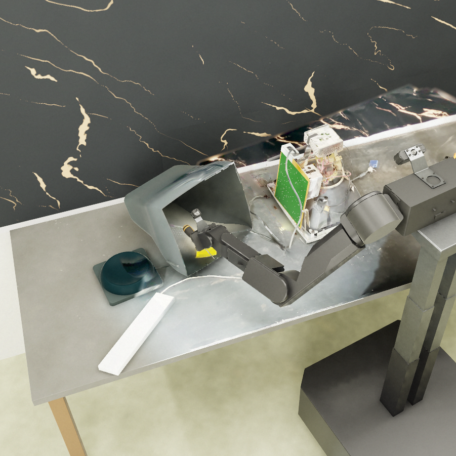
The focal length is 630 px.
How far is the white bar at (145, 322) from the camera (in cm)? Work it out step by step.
True size ≈ 33.3 cm
Opposite edges: (106, 372), (167, 295)
Size in the image = √((167 − 106)² + (372 − 295)²) = 98 px
Distance = focal length × true size / size in the image = 630 × 33.3 / 98 = 214.1 cm
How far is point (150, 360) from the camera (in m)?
1.998
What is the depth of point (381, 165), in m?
2.691
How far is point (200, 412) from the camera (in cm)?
268.7
